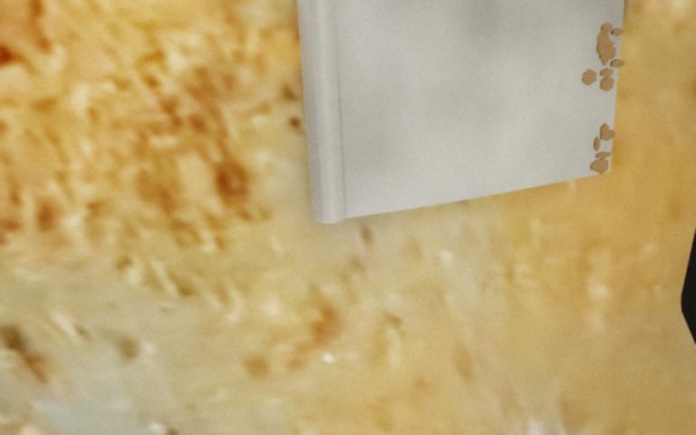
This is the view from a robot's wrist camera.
Find which of the point at [298, 404] and the point at [16, 4] lies farther from the camera. Format: JSON
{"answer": "point at [298, 404]"}
Find which of the point at [152, 149] and the point at [665, 88] lies farther from the camera. Format: JSON
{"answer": "point at [665, 88]"}
Find which of the point at [653, 390] and the point at [420, 246] lies farther from the camera. Format: JSON
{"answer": "point at [653, 390]"}
Looking at this photo, what's the depth of the point at [441, 127], in centimeters? Format: JSON
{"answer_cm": 17.9}
What's the 3D distance the point at [298, 404] to the point at [420, 246], in centimeters? Format: JSON
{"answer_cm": 5.8}
